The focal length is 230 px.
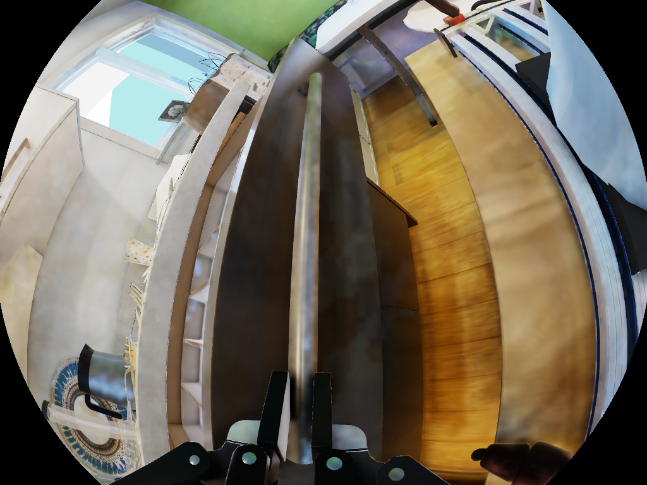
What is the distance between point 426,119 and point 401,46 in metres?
0.759

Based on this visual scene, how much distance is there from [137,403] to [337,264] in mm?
277

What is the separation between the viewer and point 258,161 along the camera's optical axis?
0.151 m

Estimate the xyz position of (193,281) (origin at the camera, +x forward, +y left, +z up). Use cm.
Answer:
(54.6, 35.6, -10.8)

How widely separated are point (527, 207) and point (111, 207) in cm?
112.5

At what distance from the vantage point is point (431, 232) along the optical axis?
0.923 metres

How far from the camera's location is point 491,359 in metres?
0.568

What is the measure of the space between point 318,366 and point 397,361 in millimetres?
524

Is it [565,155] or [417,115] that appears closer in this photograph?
[565,155]

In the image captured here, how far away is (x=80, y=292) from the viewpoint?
456mm

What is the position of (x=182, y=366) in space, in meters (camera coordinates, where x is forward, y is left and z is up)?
(0.440, 0.359, -0.317)

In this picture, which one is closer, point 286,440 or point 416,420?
point 286,440

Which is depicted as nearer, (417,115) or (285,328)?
(285,328)

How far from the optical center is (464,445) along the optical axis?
0.478 m

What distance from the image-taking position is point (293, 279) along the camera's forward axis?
0.110m

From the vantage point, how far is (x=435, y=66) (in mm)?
209

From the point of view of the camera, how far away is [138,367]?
167 millimetres

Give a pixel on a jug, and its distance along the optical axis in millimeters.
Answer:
(102, 366), 302 millimeters
